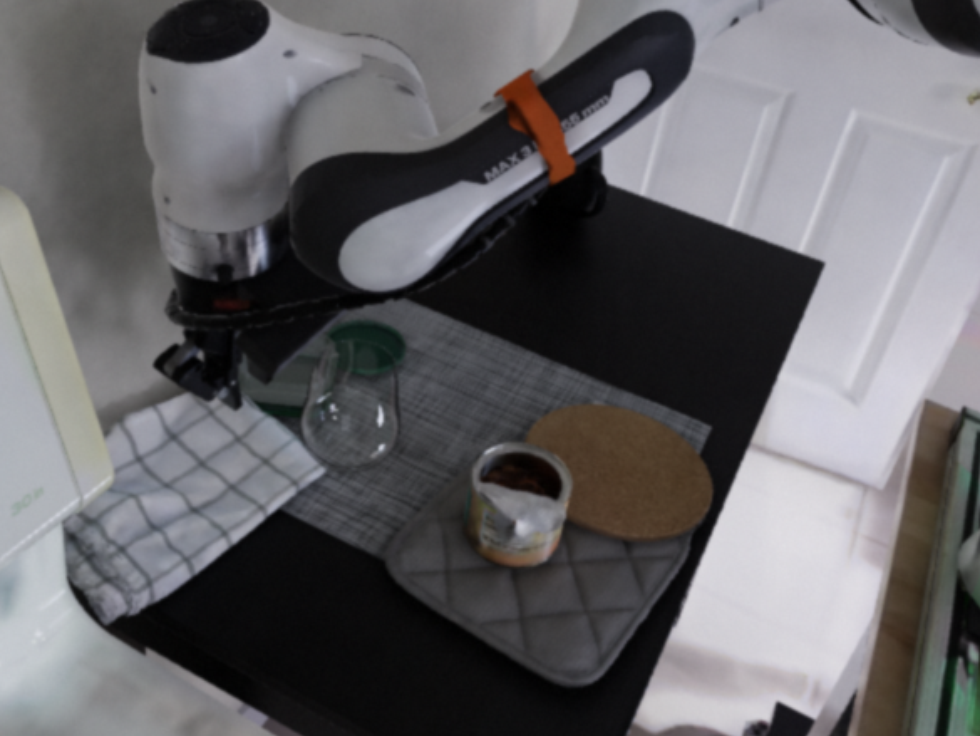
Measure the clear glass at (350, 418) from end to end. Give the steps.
Actual span ≈ 11.7 cm
Opposite edges: (350, 339), (350, 472)
Span in the image = 472 - 339 = 133 px
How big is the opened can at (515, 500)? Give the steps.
Actual span ≈ 10.5 cm
Opposite edges: (500, 566), (529, 444)
Span in the image = √((529 - 500)² + (566 - 444)²) = 125 px
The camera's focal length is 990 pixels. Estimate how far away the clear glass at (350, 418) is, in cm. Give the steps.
Distance = focal length × actual span / span in the image = 990 × 11.7 / 133 = 87.1 cm
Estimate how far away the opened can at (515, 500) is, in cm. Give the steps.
Distance = focal length × actual span / span in the image = 990 × 10.5 / 125 = 83.2 cm
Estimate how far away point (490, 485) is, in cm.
79.9
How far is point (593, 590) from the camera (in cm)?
81.6
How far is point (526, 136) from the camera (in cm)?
55.1
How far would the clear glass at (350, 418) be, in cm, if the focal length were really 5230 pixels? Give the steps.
Distance = focal length × actual span / span in the image = 5230 × 11.7 / 133 = 460.1 cm
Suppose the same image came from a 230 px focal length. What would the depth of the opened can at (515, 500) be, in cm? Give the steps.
Distance = focal length × actual span / span in the image = 230 × 10.5 / 125 = 19.3 cm
